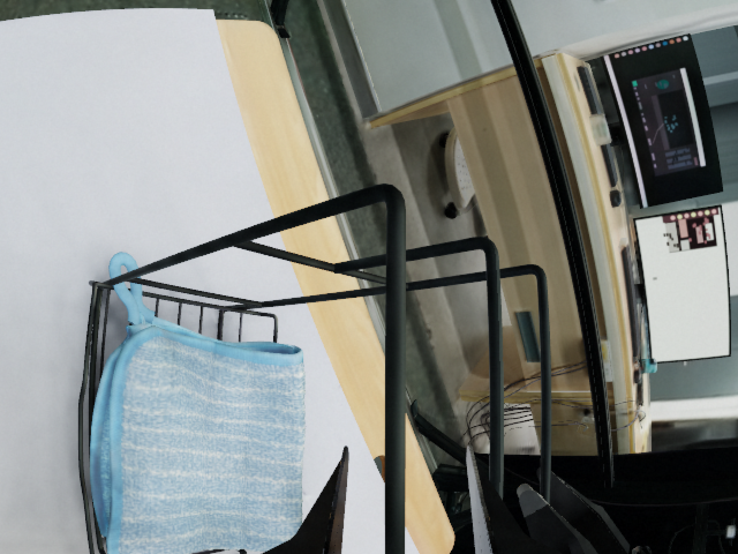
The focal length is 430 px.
The estimated depth of the black wire rack at (394, 349) from the camera is 8.8 centimetres.
Relative to the camera, the surface at (148, 106) is deeper than the surface at (50, 259) by 6.0 centimetres.
The distance from the surface at (31, 403) to the surface at (44, 478) is 5.2 centimetres.
Depth-wise, of the surface at (129, 22) and the surface at (31, 403), the nearer is the surface at (31, 403).
The z-distance from the camera to the surface at (333, 503) is 7.5 centimetres.
